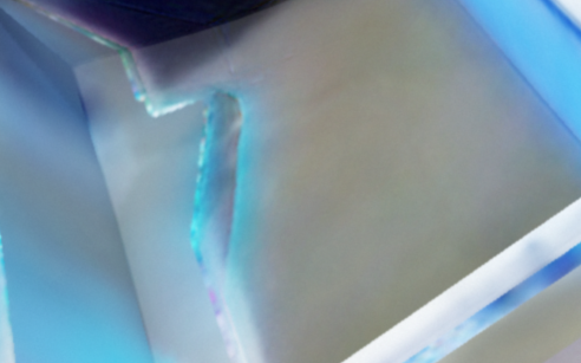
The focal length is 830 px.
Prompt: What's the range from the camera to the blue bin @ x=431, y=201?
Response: About 294 mm

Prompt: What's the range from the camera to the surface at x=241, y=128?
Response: About 366 mm

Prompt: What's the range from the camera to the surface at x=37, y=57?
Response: About 407 mm

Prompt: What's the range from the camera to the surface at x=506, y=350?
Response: About 223 mm

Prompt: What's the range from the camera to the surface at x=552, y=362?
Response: About 298 mm

